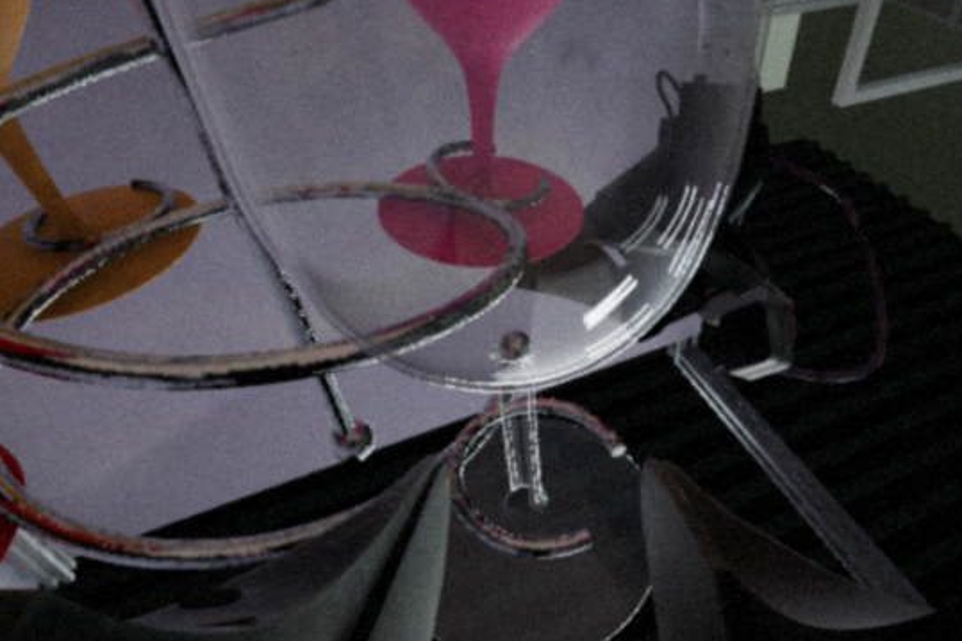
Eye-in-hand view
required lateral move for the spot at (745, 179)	Right
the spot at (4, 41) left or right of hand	Left
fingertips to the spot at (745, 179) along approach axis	30.7 centimeters
